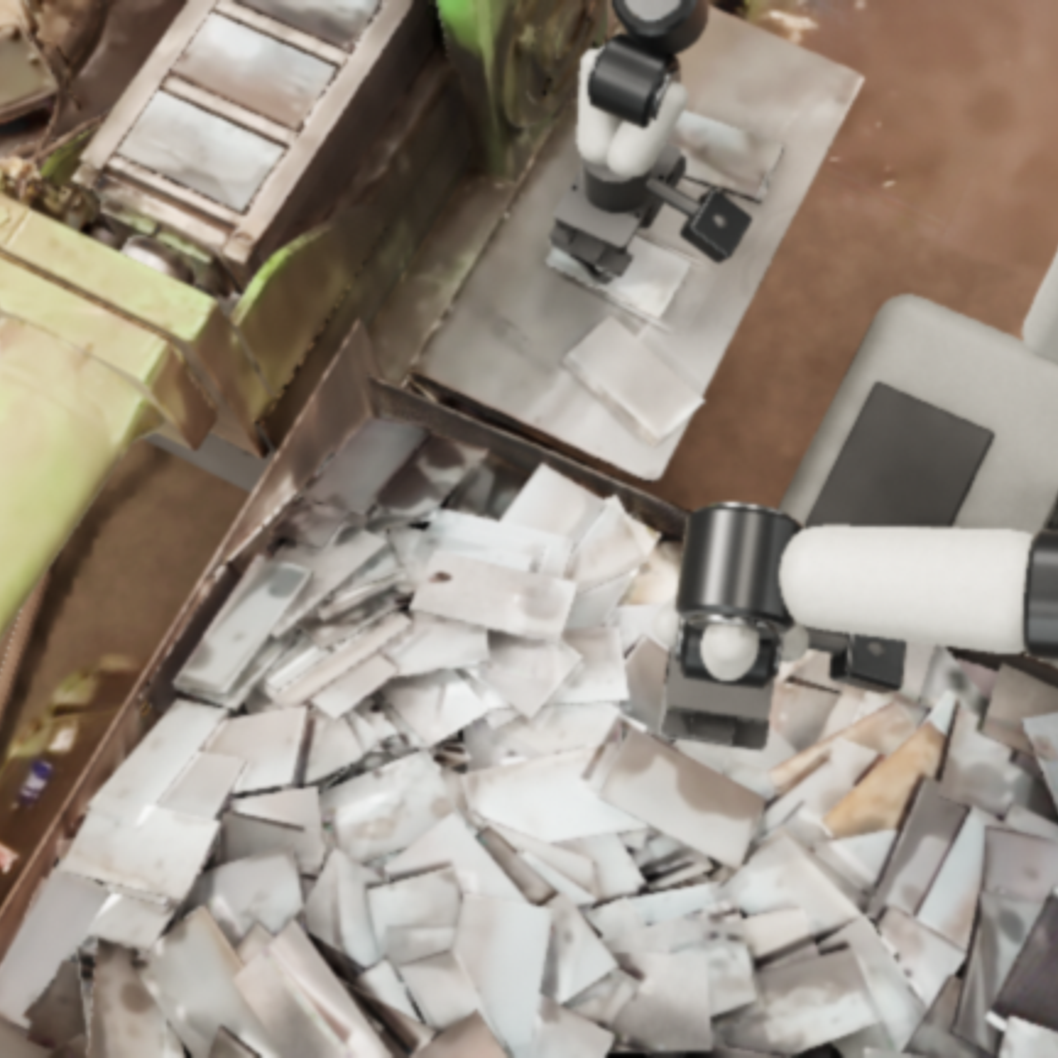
**Question:** Before I go further, how long is the loose metal plate @ (655,787)? A rough figure will do.
**Answer:** 0.1 m

